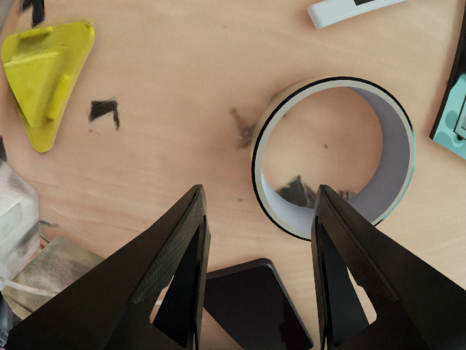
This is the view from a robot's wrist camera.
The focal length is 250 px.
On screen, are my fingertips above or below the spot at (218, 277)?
above

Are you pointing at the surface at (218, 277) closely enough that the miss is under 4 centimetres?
no

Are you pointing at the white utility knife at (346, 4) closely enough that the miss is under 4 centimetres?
no

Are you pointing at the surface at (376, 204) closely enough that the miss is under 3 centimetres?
no

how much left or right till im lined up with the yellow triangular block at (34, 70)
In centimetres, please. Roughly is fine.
left: 13 centimetres

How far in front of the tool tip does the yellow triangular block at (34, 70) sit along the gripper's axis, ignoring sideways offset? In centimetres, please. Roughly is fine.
4 centimetres

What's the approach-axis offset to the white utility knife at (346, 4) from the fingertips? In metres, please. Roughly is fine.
0.06 metres

